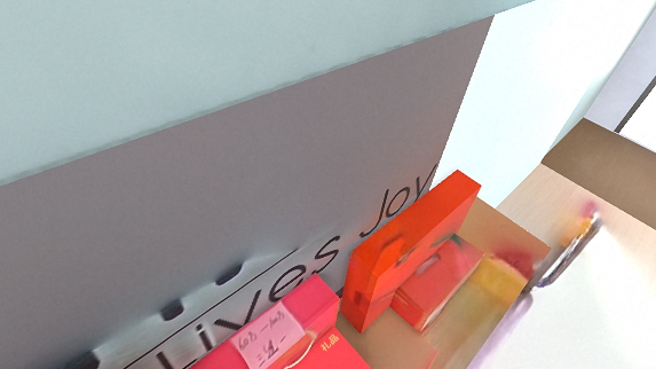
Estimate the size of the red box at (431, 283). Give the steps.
True span ≈ 35.8 cm
Edges: (401, 318), (468, 242)
Apparent span = √((468 − 401)² + (318 − 242)²) = 101 px
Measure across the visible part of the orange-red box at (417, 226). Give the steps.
True span ≈ 60.6 cm
Edges: (340, 310), (466, 175)
Apparent span = √((466 − 340)² + (310 − 175)²) = 185 px
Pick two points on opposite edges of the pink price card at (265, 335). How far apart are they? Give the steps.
True span ≈ 9.9 cm
Edges: (253, 318), (281, 356)
Apparent span = √((281 − 253)² + (356 − 318)²) = 47 px
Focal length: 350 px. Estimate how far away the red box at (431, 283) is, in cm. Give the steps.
Depth = focal length × true span ÷ apparent span = 350 × 35.8 ÷ 101 = 124.1 cm
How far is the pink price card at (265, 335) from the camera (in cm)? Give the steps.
Depth = focal length × true span ÷ apparent span = 350 × 9.9 ÷ 47 = 73.7 cm
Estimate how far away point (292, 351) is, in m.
0.774
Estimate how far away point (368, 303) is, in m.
0.990
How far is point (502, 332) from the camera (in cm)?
190.8
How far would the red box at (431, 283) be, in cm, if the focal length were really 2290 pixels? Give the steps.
Depth = focal length × true span ÷ apparent span = 2290 × 35.8 ÷ 101 = 811.7 cm
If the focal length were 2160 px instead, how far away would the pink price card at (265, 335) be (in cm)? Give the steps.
Depth = focal length × true span ÷ apparent span = 2160 × 9.9 ÷ 47 = 455.0 cm
